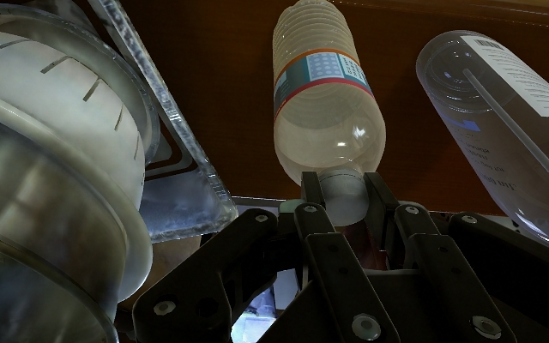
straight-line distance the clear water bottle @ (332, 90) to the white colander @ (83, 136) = 16.3 centimeters
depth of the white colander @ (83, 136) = 22.1 centimeters
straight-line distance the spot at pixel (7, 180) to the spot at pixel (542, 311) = 22.2 centimeters
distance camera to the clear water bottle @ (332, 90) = 17.5 centimeters
